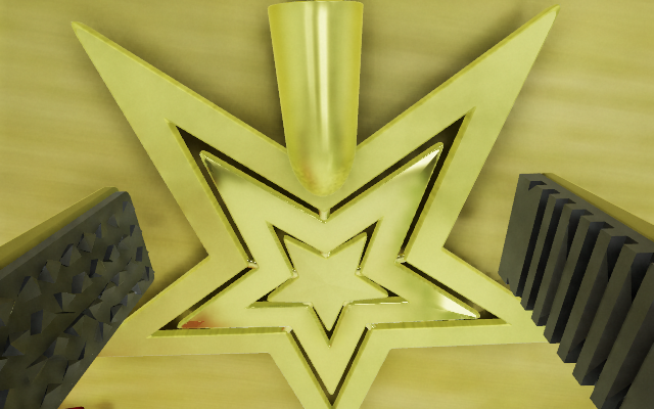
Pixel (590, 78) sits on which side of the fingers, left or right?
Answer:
right
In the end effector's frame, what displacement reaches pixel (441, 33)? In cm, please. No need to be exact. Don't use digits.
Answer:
right: three centimetres, up: four centimetres, forward: two centimetres
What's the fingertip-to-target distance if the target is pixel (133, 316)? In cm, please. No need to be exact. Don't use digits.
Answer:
seven centimetres
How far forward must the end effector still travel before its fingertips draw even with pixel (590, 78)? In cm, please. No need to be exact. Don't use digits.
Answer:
two centimetres
